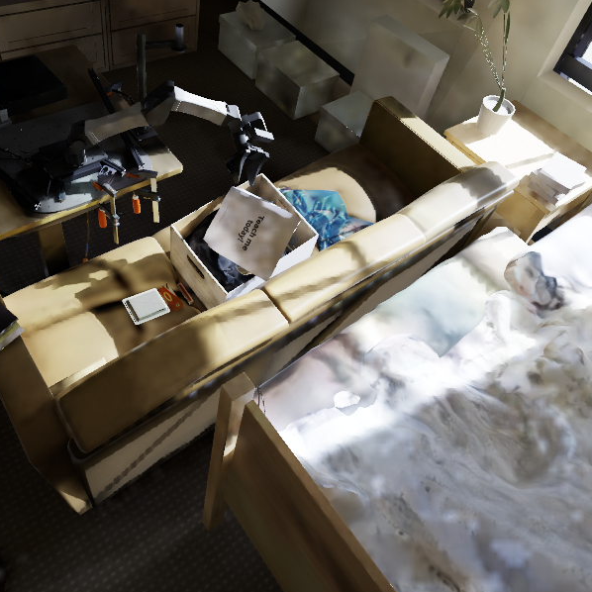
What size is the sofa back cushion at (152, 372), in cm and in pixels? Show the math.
Physical size ≈ 59.2 cm
Edges: (64, 427), (270, 300)
Size in pixels = √((270 − 64)² + (427 − 300)²) = 242 px
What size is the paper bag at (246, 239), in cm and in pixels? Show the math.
Physical size ≈ 22.7 cm
Edges: (234, 262), (267, 201)
Size in pixels = √((267 − 234)² + (262 − 201)²) = 69 px
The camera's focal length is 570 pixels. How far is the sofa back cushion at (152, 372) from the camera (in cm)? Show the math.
Depth = focal length × physical size / size in pixels = 570 × 59.2 / 242 = 139.4 cm
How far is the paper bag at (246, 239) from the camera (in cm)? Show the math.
Depth = focal length × physical size / size in pixels = 570 × 22.7 / 69 = 187.5 cm
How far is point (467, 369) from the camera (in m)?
1.700
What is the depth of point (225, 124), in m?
1.889
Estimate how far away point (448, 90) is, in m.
3.255
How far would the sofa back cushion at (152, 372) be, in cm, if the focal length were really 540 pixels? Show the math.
Depth = focal length × physical size / size in pixels = 540 × 59.2 / 242 = 132.1 cm
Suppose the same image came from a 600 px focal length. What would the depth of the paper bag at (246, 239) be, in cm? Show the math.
Depth = focal length × physical size / size in pixels = 600 × 22.7 / 69 = 197.4 cm
